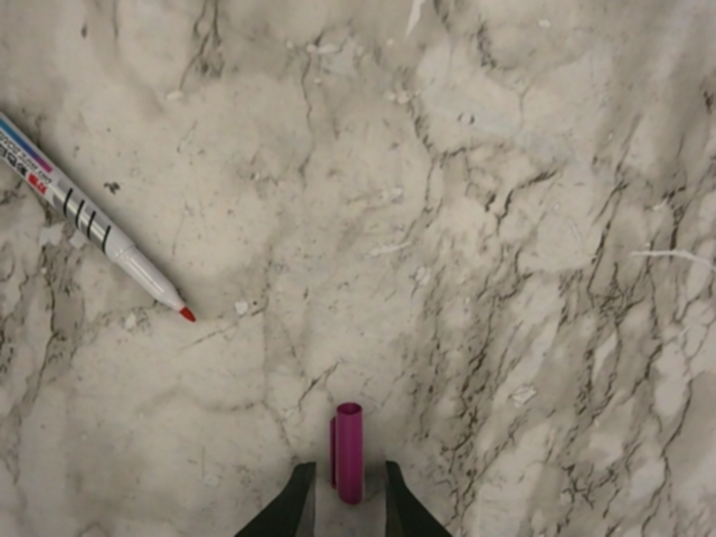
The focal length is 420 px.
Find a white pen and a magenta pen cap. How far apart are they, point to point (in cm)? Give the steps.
White pen: at (78, 212), depth ≈ 15.3 cm
Magenta pen cap: at (352, 440), depth ≈ 17.2 cm
Gap across the image ≈ 13.4 cm
Depth gap = 17.2 − 15.3 = 1.9 cm
Distance = √(gap across the image² + depth gap²) = √(13.4² + 1.9²) = 13.5 cm
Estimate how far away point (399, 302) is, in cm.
17.1
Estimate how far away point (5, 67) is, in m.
0.152
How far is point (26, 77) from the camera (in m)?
0.153
